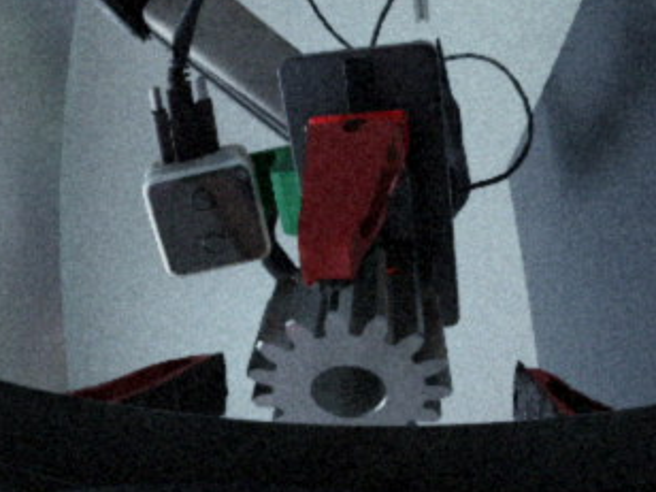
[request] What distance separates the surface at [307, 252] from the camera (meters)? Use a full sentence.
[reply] The distance from the camera to the surface at [307, 252] is 0.104 m.
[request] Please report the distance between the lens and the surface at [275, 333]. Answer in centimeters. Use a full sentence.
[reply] The estimated depth of the surface at [275, 333] from the camera is 10.7 cm.
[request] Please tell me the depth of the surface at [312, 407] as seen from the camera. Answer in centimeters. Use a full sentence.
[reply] The estimated depth of the surface at [312, 407] from the camera is 11.2 cm.
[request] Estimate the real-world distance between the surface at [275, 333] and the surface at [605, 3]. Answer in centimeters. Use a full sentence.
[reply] The surface at [275, 333] and the surface at [605, 3] sit about 43.9 cm from each other.
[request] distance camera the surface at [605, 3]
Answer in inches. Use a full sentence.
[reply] Looking through the camera, the surface at [605, 3] is about 15.3 in away.
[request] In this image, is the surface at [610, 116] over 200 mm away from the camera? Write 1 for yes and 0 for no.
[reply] 1
